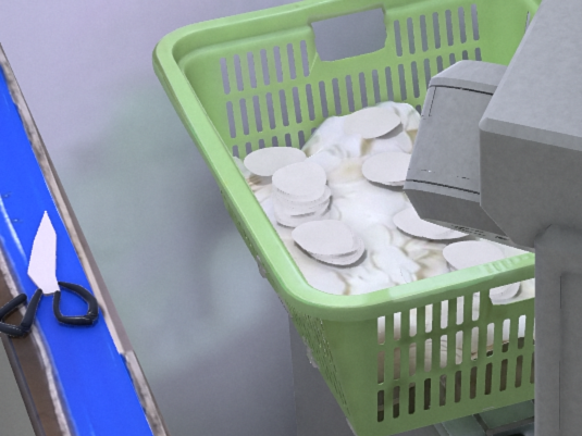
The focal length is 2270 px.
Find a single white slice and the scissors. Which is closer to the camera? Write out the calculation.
Single white slice: pixel (370, 121), depth ≈ 236.8 cm
Scissors: pixel (40, 251), depth ≈ 173.7 cm
Comparison: 173.7 < 236.8
Closer: scissors
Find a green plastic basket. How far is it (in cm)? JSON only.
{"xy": [183, 54], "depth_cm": 232.2}
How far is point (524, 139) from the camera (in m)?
1.290
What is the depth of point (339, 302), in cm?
191.2
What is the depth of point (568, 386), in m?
1.372
